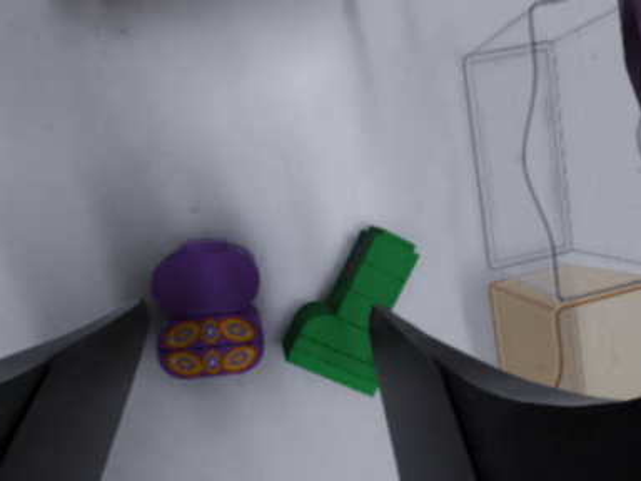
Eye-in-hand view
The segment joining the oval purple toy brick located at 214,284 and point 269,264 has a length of 5 cm.
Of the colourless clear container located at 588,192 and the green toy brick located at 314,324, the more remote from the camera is the colourless clear container.
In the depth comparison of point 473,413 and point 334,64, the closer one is point 473,413.
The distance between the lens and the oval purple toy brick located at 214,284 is 23 cm.
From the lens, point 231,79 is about 25 cm away.
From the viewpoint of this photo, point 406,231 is 28 cm away.
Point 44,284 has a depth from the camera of 24 cm.
